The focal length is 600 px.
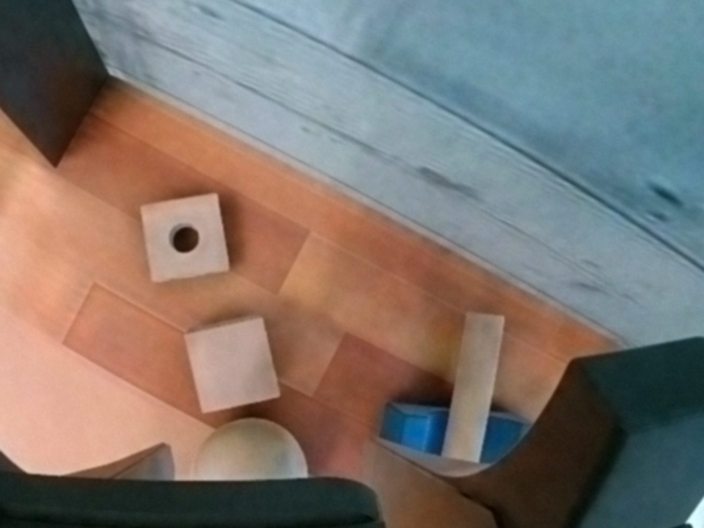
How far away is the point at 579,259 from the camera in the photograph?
18.5cm

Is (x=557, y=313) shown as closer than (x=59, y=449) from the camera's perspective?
No

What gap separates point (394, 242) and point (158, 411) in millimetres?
119

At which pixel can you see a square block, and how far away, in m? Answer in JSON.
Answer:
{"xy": [159, 217], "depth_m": 0.216}

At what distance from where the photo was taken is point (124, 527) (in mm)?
39

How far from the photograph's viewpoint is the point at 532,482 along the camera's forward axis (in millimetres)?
65

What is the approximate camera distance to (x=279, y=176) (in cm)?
24.2

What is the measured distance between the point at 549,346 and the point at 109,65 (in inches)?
8.82

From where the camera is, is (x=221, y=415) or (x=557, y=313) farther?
(x=557, y=313)

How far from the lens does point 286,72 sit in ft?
0.49

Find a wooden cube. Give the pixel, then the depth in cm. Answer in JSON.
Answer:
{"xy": [234, 360], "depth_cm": 20.5}

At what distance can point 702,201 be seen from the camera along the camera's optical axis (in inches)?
4.39

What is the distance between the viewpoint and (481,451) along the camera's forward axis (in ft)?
0.78

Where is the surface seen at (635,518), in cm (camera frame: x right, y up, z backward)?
(3.2, -2.9, -5.9)

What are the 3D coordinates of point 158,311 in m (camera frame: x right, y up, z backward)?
(-0.076, -0.020, -0.230)

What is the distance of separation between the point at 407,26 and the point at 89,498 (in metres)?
0.09

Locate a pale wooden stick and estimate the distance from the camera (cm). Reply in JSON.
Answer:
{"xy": [464, 438], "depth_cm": 22.5}

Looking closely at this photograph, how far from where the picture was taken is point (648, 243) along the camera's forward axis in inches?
5.75

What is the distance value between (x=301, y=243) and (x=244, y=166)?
0.128ft

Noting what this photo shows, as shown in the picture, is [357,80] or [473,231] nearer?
[357,80]
